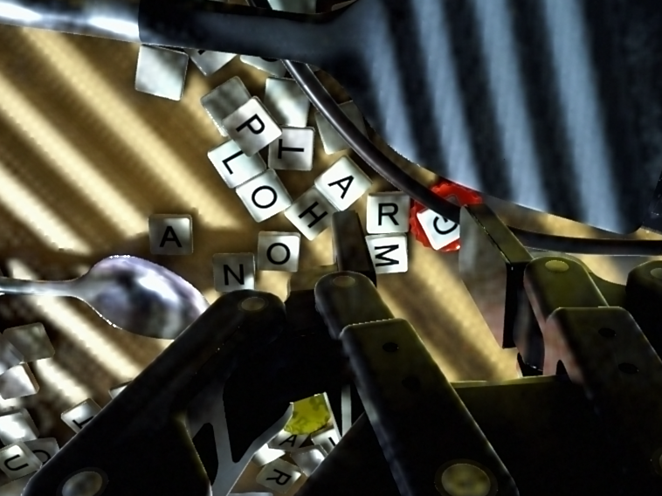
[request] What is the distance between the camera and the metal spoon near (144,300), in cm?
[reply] 29.4
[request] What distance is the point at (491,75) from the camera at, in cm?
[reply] 22.5
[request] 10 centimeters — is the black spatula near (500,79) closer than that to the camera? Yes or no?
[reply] no
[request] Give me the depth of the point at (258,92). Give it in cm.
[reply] 25.7
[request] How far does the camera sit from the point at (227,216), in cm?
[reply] 28.1
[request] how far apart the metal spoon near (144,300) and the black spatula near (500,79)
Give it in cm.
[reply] 18.3
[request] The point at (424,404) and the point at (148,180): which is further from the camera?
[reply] point at (148,180)
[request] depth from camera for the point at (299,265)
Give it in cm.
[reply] 29.4
